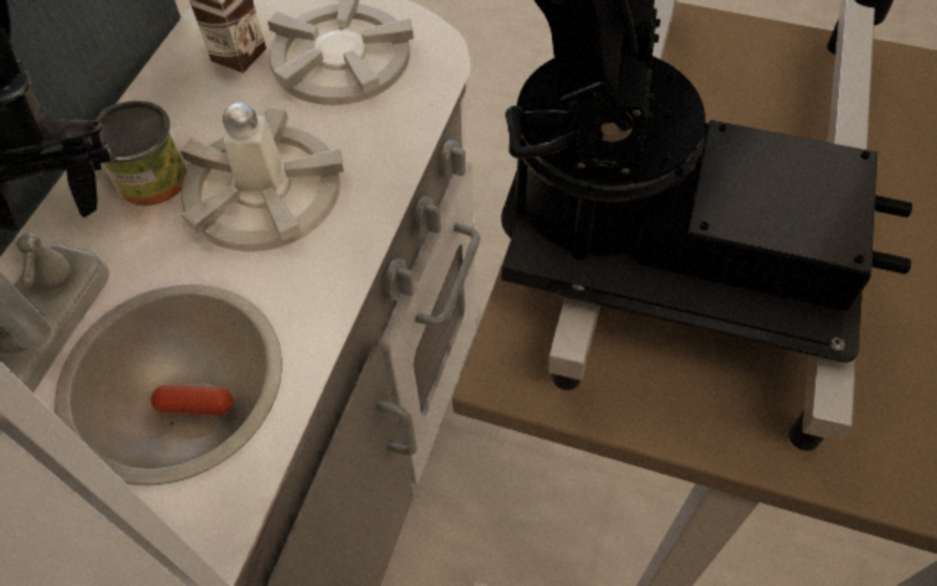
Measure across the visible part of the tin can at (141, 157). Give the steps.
Actual span: about 8.6 cm
Opposite edges: (121, 102), (159, 203)
Span in the image = sqrt((159 - 121)^2 + (203 - 102)^2) = 108 px
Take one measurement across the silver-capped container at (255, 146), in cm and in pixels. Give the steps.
Actual span: about 4.0 cm
Opposite edges: (226, 155), (273, 141)
Span in the image = sqrt((273 - 226)^2 + (155 - 141)^2) = 49 px
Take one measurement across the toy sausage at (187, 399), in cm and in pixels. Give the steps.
Actual span: about 6.3 cm
Opposite edges: (150, 398), (233, 402)
Span in the image = sqrt((233 - 150)^2 + (402 - 398)^2) = 83 px
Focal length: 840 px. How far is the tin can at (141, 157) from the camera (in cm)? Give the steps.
Distance from the camera = focal length * actual span / span in the image = 840 * 8.6 / 108 = 66.9 cm
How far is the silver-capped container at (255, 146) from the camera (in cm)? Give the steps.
Distance from the camera = focal length * actual span / span in the image = 840 * 4.0 / 49 = 68.6 cm
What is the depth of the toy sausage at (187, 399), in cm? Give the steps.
Distance from the camera = focal length * actual span / span in the image = 840 * 6.3 / 83 = 63.8 cm
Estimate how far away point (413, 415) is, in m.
0.898
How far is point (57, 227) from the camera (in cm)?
69.4
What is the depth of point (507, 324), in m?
0.532
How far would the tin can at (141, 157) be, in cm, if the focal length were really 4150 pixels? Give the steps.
Distance from the camera = focal length * actual span / span in the image = 4150 * 8.6 / 108 = 330.5 cm
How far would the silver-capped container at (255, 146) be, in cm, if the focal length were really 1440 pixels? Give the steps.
Distance from the camera = focal length * actual span / span in the image = 1440 * 4.0 / 49 = 117.6 cm
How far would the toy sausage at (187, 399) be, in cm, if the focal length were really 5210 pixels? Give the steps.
Distance from the camera = focal length * actual span / span in the image = 5210 * 6.3 / 83 = 395.5 cm
